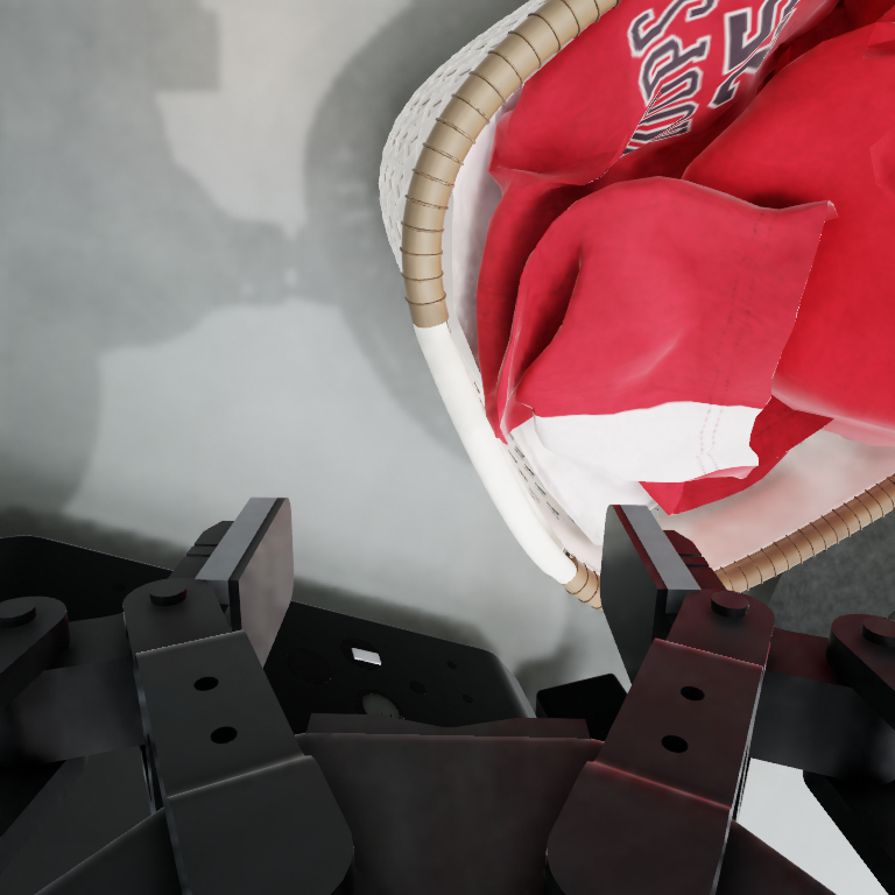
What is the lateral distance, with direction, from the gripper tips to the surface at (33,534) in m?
0.202 to the left
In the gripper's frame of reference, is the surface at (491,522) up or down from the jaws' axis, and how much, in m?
0.116 down
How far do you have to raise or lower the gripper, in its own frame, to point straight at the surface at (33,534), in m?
0.091 down
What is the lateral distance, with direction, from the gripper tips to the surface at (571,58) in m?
0.034 to the right
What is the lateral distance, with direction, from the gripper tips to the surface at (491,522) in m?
0.024 to the right
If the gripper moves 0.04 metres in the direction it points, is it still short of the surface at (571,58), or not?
Yes
